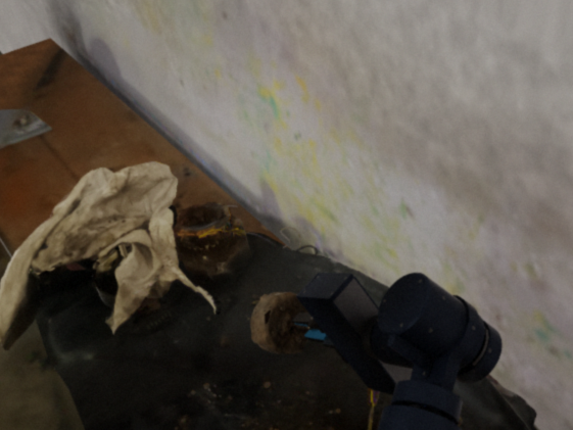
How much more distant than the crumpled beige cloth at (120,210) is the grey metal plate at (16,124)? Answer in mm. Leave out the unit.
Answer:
432
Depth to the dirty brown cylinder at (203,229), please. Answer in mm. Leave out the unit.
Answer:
1102
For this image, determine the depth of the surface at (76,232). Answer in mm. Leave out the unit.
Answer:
1063
